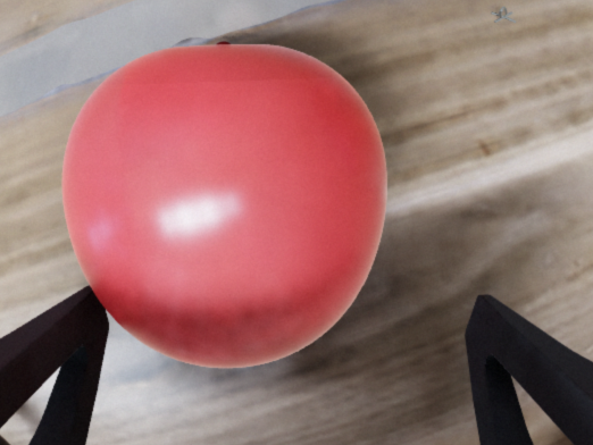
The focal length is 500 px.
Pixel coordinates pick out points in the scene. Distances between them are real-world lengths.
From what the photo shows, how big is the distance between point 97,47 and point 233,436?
0.446 feet

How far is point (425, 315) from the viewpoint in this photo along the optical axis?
6.16 inches

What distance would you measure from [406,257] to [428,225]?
1.2 centimetres

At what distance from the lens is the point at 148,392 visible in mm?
156

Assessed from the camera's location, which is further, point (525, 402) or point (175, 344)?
point (525, 402)

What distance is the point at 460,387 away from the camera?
0.16 metres

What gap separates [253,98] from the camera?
0.273 feet

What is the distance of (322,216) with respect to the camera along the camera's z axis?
0.09 meters

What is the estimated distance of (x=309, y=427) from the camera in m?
0.16

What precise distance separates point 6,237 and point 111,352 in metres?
0.05

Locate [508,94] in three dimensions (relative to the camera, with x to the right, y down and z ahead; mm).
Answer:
(70, -42, 152)

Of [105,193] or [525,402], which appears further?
[525,402]

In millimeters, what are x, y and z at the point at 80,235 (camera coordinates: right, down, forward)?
(-42, 3, 91)

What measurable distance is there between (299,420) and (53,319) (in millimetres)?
94

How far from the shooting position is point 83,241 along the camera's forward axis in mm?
91

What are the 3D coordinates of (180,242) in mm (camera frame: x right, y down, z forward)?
(-19, 3, 82)

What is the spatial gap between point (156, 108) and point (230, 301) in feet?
0.12

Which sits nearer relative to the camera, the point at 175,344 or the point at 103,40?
the point at 175,344

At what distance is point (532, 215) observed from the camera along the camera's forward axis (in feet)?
0.51

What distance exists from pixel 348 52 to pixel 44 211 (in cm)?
11.1

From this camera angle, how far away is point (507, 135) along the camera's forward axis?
0.15m
